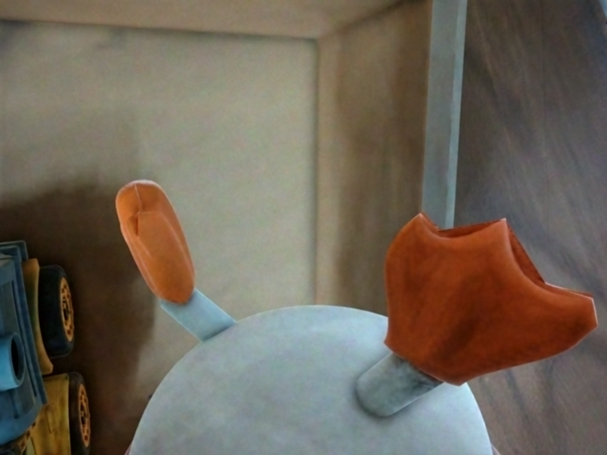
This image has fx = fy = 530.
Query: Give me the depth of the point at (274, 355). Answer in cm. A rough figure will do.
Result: 6 centimeters or so.
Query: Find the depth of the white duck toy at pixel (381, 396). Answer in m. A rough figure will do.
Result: Somewhere near 0.06 meters.
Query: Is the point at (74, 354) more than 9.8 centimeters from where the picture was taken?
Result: Yes
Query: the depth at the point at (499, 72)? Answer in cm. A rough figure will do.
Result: Around 25 centimeters.
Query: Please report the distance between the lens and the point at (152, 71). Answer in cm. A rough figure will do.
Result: Its depth is about 20 centimeters.
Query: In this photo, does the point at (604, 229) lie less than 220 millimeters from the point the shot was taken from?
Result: No
